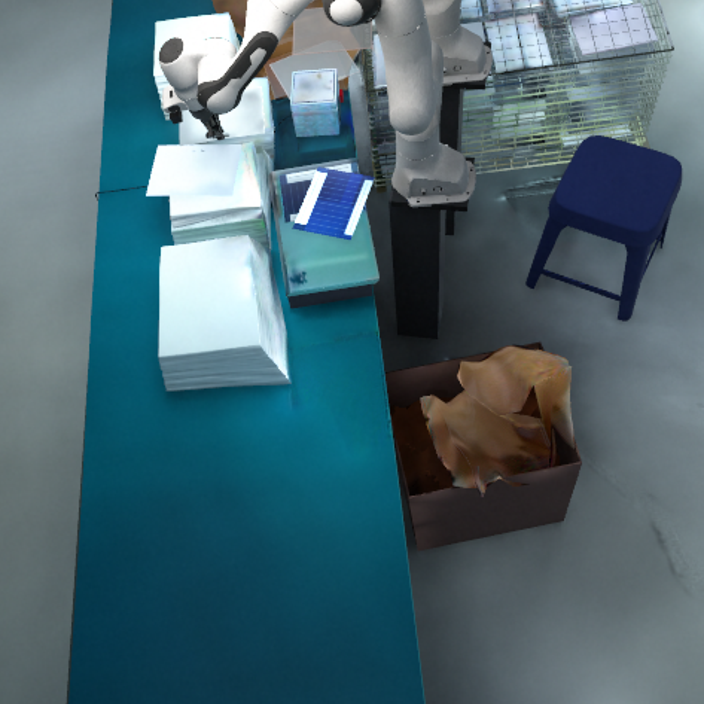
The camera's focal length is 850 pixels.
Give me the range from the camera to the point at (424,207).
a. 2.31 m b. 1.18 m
a
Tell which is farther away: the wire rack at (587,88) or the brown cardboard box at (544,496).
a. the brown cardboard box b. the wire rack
b
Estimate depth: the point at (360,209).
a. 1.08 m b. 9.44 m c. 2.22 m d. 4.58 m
c
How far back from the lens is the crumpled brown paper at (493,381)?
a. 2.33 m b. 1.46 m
a
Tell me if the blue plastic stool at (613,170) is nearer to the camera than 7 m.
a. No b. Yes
b
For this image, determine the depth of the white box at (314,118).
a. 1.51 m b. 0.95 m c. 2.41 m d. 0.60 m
c
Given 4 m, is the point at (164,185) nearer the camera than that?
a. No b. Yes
b
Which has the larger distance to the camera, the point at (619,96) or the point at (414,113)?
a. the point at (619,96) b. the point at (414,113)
a
